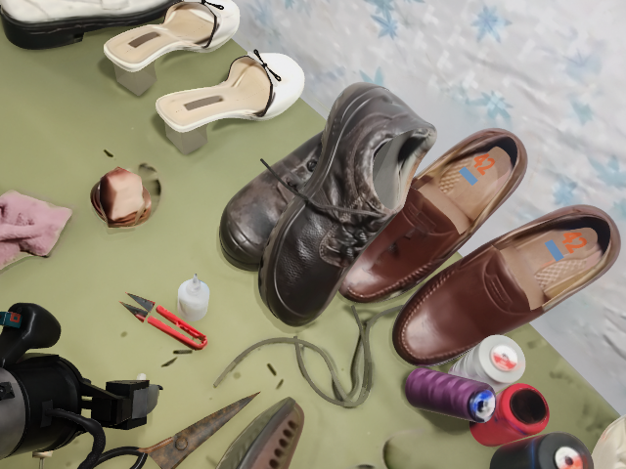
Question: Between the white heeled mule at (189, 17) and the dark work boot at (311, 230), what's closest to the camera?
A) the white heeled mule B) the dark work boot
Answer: B

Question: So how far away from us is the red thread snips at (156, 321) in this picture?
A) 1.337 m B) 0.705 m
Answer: B

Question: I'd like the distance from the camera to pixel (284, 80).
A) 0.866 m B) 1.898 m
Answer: A

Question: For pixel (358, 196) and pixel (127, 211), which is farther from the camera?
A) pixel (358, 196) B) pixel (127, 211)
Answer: B

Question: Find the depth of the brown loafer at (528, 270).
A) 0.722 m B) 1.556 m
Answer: A

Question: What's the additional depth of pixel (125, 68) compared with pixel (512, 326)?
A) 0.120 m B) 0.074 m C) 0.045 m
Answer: A

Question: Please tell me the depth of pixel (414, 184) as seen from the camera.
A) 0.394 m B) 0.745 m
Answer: B

